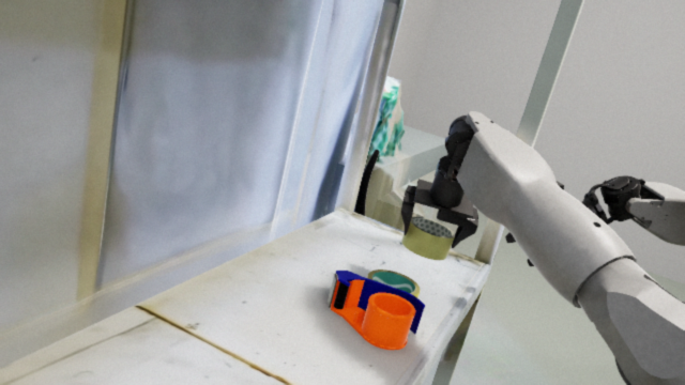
- Along the viewing direction, how far away is the metal rack post located at (374,95) (m)? Use a full sentence.
- The camera sees the metal rack post located at (374,95) at a depth of 1.36 meters.
- How far is the spot at pixel (375,55) beyond the spot at pixel (508,198) as seen from the camera (m)? Use a full sentence.
- The distance from the camera to the spot at pixel (375,55) exceeds that to the spot at pixel (508,198) by 0.54 meters.
- Find the distance between the pale yellow tape roll located at (425,237) and the camera. (in m) Use a full sentence.
- The pale yellow tape roll located at (425,237) is at a depth of 1.04 meters.
- what's the real distance the pale yellow tape roll located at (425,237) to the metal rack post located at (374,95)
(in m) Use a full sentence.
- The distance from the pale yellow tape roll located at (425,237) to the metal rack post located at (374,95) is 0.45 meters.
- The spot at pixel (603,235) vs the spot at pixel (681,327): how much deeper into the scene is the first (m)? Use a full sentence.
- Behind the spot at pixel (681,327), at a greater camera distance, sits the spot at pixel (603,235), by 0.11 meters.
- Guess how far the spot at pixel (379,314) is from the lens. (in m) Use a full sentence.
- From the viewpoint of this photo, the spot at pixel (379,314) is 0.87 meters away.
